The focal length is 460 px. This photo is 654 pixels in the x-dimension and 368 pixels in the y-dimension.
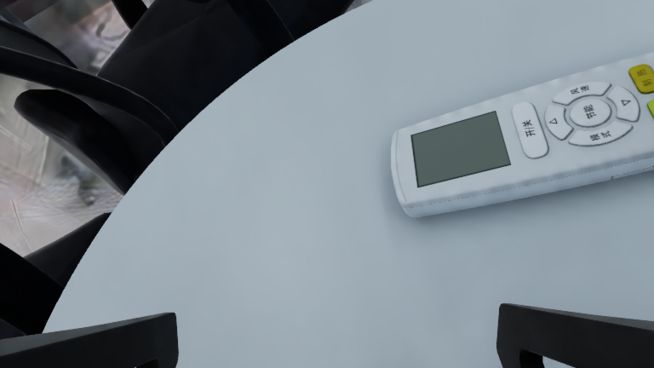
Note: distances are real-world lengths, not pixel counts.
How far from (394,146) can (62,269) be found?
2.013 ft

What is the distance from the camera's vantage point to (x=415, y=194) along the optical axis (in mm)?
209

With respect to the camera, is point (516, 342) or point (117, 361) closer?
point (117, 361)

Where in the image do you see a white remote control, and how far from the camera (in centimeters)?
(571, 123), 19.4 centimeters

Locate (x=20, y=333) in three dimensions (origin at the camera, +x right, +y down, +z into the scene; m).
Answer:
(-0.414, 0.201, 0.618)

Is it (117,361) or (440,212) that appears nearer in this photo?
(117,361)

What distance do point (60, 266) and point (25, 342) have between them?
2.266 feet

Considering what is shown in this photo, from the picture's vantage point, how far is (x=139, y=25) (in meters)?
1.004

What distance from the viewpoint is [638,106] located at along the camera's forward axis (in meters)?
0.184

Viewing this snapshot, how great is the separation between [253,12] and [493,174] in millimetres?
540

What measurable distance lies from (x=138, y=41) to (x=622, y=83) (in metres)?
0.968

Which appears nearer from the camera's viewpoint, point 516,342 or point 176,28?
point 516,342

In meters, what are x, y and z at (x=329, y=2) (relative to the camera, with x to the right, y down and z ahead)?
(0.005, -0.310, 0.782)

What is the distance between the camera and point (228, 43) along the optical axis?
31.06 inches

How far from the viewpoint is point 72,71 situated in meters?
0.545

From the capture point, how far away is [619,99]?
18.9 centimetres

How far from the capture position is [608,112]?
188 mm

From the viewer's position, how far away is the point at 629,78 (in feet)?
0.634
